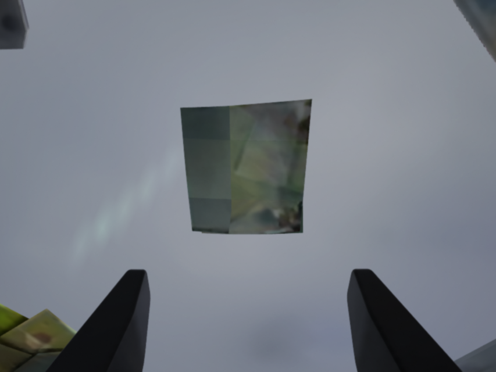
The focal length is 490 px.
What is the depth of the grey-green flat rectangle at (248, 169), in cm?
14.8
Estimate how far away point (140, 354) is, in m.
0.104
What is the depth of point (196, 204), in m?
0.154
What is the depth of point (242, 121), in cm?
13.9
